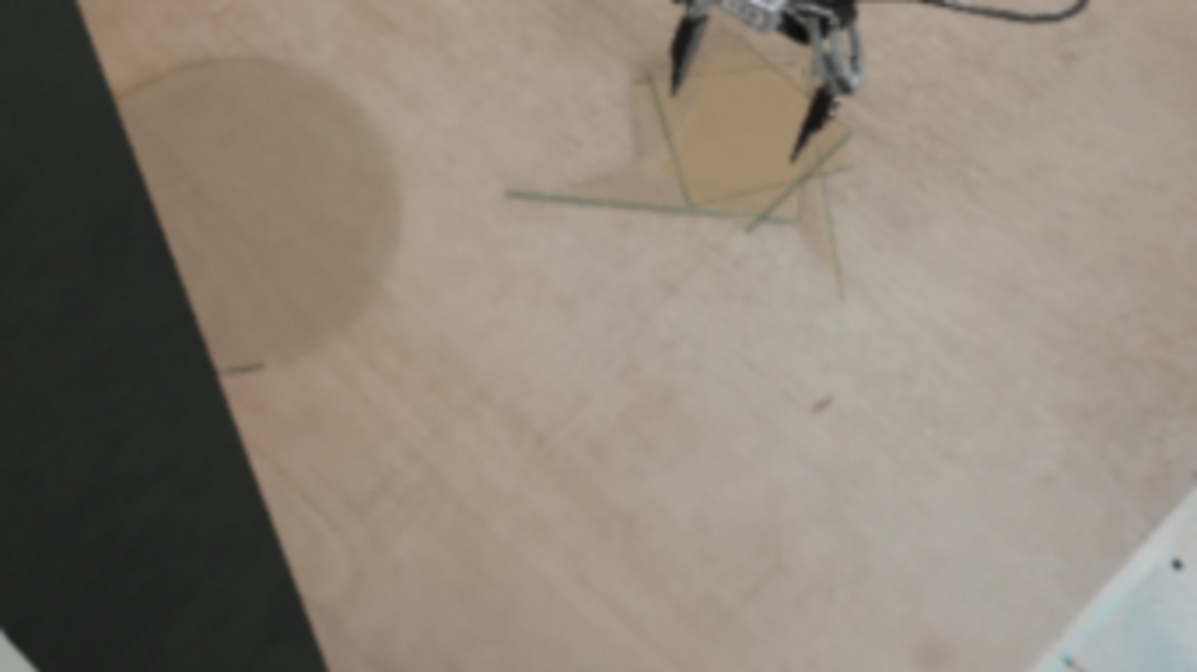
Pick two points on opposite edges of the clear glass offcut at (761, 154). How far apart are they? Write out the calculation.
Actual size ≈ 9.2 cm
Edges: (697, 100), (798, 185)
Size in the image = √((798 − 697)² + (185 − 100)²) = 132 px
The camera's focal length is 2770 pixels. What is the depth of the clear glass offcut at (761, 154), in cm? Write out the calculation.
Depth = focal length × actual size / size in the image = 2770 × 9.2 / 132 = 193.1 cm
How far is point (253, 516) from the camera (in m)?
0.88
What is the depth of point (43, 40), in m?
0.59
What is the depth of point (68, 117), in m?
0.62
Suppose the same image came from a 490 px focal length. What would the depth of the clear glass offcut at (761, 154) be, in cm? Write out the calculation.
Depth = focal length × actual size / size in the image = 490 × 9.2 / 132 = 34.2 cm
